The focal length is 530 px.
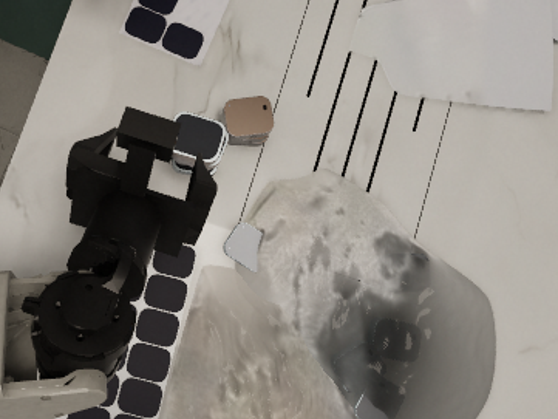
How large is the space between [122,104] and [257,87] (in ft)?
0.59

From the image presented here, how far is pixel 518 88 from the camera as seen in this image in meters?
0.77

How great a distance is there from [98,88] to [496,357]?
61.0 cm

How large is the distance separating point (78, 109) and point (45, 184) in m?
0.11

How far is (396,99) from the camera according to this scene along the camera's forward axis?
0.75m

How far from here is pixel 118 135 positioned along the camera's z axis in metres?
0.36

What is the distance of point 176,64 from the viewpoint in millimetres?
685

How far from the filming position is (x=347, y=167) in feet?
2.38

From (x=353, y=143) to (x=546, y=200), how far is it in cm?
26.0

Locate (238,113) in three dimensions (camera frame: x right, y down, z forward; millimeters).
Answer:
(-52, -115, 637)

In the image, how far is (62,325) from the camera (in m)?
0.31

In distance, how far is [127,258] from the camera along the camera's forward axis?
354 mm

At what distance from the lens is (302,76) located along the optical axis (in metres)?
0.72

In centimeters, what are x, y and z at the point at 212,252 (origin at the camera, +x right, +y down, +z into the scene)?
(-8.8, 5.5, 67.0)
